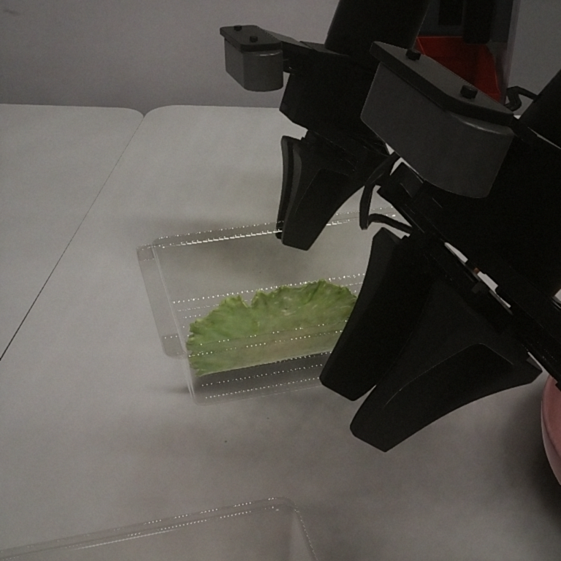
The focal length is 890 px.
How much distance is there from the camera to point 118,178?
2.697ft

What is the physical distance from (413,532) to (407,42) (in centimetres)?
31.0

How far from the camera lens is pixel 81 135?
0.912m

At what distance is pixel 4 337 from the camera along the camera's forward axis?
608mm

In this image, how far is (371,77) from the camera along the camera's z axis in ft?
2.047

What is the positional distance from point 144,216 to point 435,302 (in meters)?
0.462

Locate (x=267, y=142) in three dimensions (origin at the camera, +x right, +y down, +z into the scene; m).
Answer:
(-0.013, -0.139, 0.894)

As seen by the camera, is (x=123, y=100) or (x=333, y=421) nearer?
(x=333, y=421)

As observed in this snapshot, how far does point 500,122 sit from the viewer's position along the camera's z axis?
11.18 inches

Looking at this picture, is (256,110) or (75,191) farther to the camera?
(256,110)

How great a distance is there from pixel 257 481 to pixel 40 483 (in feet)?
0.392

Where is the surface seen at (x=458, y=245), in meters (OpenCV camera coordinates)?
(0.065, -0.013, 0.325)

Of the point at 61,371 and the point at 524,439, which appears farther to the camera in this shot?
the point at 61,371

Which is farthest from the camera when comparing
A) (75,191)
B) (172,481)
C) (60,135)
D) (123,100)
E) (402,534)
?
(123,100)

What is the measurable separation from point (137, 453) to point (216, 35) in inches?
21.98

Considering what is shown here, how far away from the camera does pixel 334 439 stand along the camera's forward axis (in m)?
0.520

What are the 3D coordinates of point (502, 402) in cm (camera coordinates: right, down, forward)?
(13.7, 7.5, 54.8)

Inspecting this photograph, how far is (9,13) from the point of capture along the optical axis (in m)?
0.945

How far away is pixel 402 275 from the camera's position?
37.2 cm

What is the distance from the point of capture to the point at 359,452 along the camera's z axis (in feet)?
1.675

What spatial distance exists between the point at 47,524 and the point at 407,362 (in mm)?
230

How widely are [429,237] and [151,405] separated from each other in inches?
9.74

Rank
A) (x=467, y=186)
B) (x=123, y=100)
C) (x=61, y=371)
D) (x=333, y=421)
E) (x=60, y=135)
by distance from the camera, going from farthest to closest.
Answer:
(x=123, y=100)
(x=60, y=135)
(x=61, y=371)
(x=333, y=421)
(x=467, y=186)
